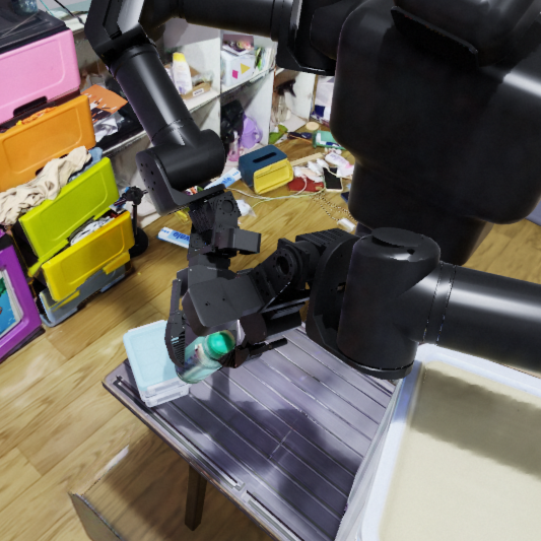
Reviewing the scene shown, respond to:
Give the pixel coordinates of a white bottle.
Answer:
(186, 83)

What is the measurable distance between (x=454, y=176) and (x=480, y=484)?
406mm

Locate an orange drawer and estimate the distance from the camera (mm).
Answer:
(15, 165), 1397 mm

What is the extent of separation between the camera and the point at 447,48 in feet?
2.093

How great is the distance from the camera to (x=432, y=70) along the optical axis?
0.696 metres

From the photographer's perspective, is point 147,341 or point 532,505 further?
point 147,341

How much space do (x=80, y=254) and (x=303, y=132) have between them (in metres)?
1.332

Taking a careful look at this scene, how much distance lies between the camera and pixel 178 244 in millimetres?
2062

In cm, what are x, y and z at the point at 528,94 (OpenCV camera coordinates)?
(29.6, -20.2, 64.8)

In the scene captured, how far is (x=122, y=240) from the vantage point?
67.50 inches

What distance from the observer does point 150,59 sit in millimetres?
838

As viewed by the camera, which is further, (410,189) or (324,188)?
(324,188)

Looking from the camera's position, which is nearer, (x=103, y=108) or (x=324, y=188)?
(x=103, y=108)

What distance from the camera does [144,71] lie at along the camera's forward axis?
82.8 cm

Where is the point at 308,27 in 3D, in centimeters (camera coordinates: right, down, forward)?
(5.6, -36.3, 83.3)

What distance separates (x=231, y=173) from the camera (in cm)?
232.8

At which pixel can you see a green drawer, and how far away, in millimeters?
(72, 197), 1509 millimeters

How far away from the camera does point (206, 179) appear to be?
85.3 centimetres

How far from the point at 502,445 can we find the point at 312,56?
60.4 centimetres

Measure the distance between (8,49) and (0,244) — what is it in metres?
0.491
